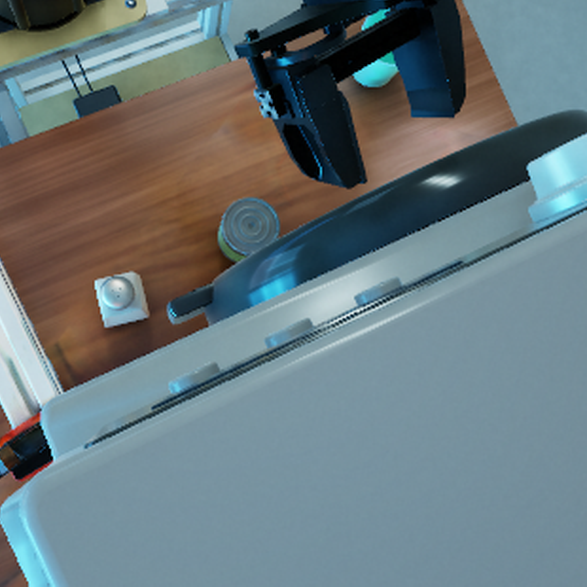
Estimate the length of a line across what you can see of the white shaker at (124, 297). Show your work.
True size ~ 3.2 cm
Endpoints: (100, 304), (143, 293)
Size in the image = sqrt((143 - 100)**2 + (304 - 293)**2) = 44 px
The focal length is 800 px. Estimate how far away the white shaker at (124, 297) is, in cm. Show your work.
Distance = focal length * true size / size in the image = 800 * 3.2 / 44 = 58.2 cm
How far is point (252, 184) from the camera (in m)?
0.676
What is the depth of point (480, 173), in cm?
34.7
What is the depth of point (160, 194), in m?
0.660
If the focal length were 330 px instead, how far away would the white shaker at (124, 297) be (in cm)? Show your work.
Distance = focal length * true size / size in the image = 330 * 3.2 / 44 = 24.0 cm
